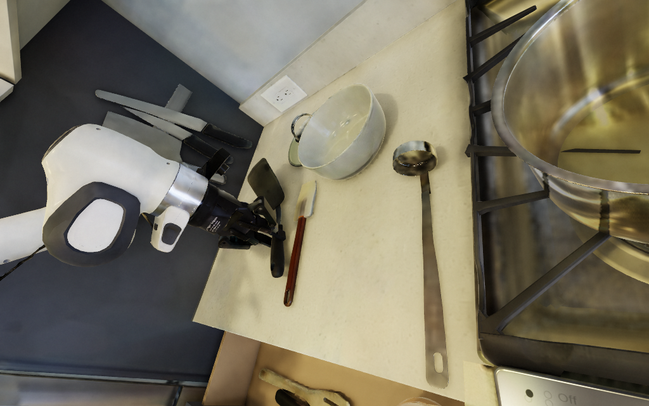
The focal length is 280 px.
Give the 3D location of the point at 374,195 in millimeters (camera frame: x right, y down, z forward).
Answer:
(81, -13, 447)

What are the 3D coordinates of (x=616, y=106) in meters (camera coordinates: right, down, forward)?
(0.243, -0.080, 0.232)

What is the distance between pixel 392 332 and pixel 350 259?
0.400 feet

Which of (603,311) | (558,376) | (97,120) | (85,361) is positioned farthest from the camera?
(97,120)

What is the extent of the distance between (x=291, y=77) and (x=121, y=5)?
43.9cm

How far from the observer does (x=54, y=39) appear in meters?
0.601

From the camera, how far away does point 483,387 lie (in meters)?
0.248

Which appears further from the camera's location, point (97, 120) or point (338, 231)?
point (97, 120)

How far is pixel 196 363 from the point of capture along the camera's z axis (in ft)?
2.288

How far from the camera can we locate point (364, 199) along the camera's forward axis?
0.460 m

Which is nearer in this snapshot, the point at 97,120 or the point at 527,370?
the point at 527,370

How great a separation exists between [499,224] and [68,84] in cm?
85.1

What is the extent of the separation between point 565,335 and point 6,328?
0.811 metres

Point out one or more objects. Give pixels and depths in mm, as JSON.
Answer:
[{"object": "carving knife", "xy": [176, 130], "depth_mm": 738}, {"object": "metal ladle", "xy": [419, 151], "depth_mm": 382}, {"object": "scraper", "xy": [307, 207], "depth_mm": 548}, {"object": "bowl", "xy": [331, 143], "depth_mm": 591}]

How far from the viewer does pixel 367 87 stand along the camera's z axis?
471 mm

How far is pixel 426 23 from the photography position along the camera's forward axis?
0.556 m

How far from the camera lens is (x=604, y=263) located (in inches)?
9.98

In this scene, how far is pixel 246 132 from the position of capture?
90.6 cm
